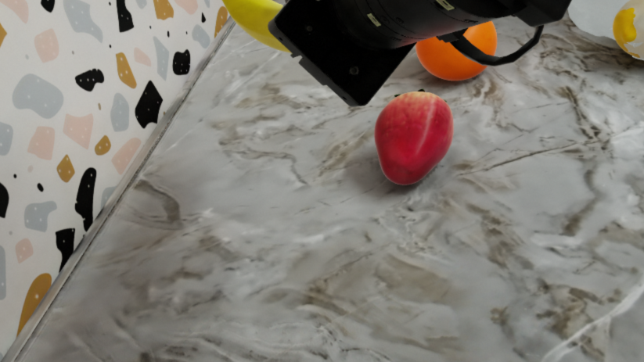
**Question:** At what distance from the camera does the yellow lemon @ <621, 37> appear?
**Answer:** 56.5 centimeters

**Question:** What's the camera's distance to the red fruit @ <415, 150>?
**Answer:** 50.3 centimeters

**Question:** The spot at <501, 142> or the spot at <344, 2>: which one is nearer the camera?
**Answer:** The spot at <344, 2>

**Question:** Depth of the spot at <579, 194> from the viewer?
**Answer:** 47.4 centimeters

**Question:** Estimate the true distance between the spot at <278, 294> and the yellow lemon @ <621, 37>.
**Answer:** 34.6 centimeters

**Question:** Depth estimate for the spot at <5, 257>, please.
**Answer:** 51.5 centimeters

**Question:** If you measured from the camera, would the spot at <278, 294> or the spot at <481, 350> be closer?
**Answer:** The spot at <481, 350>

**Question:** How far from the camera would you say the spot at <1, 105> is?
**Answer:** 52.2 centimeters

